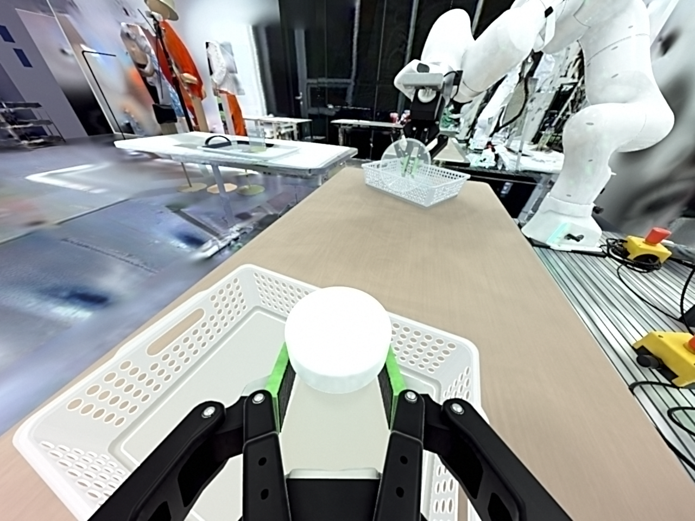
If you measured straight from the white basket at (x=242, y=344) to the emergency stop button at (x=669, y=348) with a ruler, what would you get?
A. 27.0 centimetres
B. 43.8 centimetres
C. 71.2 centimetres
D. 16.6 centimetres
C

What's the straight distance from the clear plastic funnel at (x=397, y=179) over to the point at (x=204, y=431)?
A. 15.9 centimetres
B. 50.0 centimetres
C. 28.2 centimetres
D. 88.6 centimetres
B

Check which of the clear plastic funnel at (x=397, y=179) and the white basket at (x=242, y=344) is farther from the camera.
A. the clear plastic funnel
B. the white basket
A

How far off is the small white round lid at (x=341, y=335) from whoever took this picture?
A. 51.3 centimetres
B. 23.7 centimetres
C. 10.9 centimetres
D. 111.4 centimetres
C

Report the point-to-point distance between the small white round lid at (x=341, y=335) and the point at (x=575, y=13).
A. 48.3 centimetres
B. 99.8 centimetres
B

